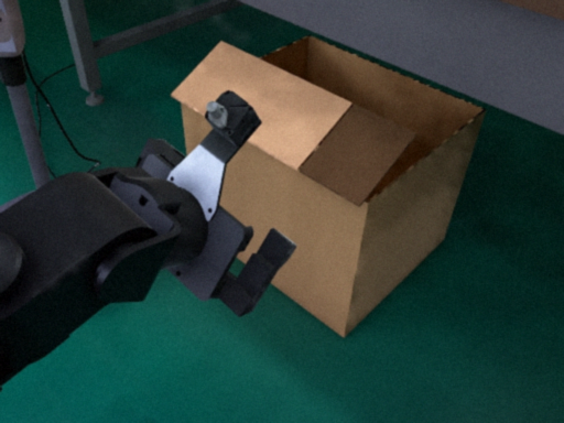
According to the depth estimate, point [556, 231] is 137.9 cm from the camera.
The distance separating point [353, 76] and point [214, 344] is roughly 69.4 cm.
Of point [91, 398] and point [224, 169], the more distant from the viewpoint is point [91, 398].
